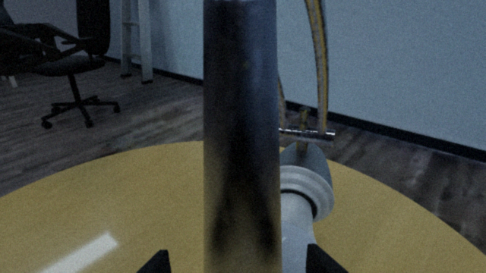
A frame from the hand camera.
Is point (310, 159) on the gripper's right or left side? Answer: right
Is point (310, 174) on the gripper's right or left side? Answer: right
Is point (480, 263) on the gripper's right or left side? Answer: right
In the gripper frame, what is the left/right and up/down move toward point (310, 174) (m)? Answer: 0.051 m right, 0.015 m down
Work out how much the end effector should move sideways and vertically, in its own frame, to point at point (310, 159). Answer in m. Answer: 0.056 m right, 0.011 m down
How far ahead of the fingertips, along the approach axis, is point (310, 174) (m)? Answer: 0.088 m
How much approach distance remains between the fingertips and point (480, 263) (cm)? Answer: 11.7 cm
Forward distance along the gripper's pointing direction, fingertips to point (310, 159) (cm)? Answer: 10.4 cm
